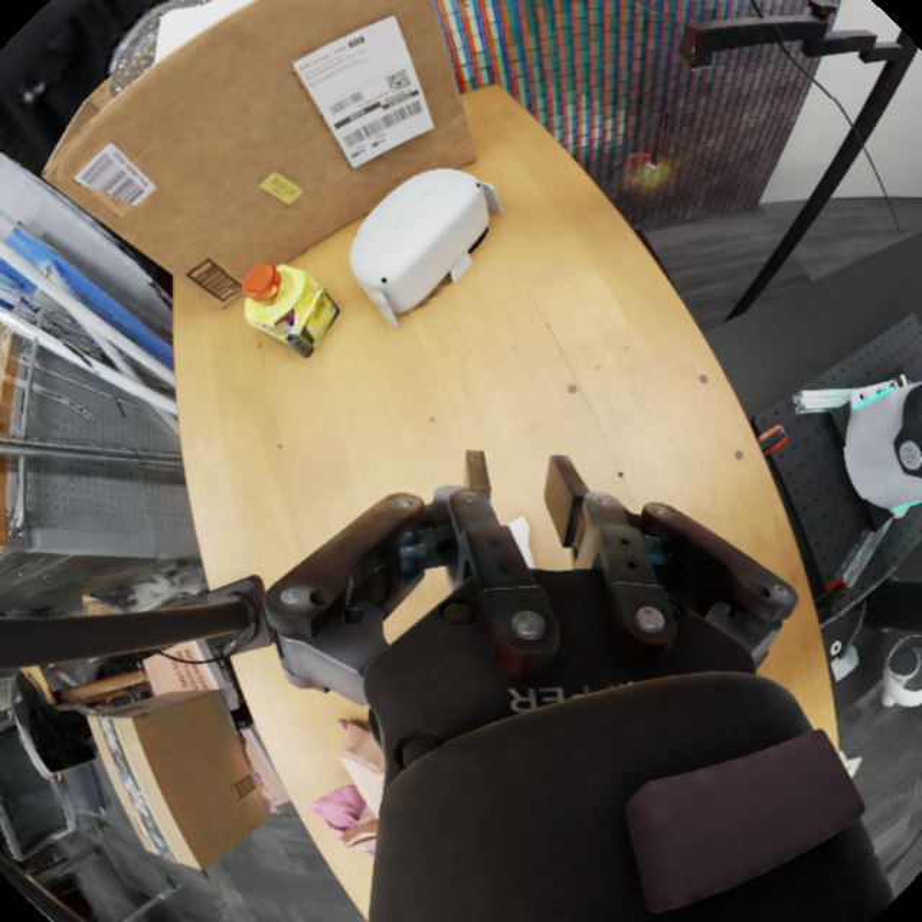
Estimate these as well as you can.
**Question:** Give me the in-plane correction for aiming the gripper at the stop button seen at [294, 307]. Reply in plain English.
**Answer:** Jog 18.0 centimetres to the left and 5.8 centimetres up.

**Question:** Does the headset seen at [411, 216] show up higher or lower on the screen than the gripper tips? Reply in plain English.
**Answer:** In the picture, the headset seen at [411, 216] appears higher than the gripper tips.

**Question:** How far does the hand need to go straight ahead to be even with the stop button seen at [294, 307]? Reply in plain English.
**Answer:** Roughly 24.8 centimetres.

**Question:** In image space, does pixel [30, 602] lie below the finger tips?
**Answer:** Yes.

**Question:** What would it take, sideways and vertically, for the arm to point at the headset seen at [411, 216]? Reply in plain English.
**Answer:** 6.5 centimetres to the left and 14.0 centimetres up to line up with the headset seen at [411, 216].

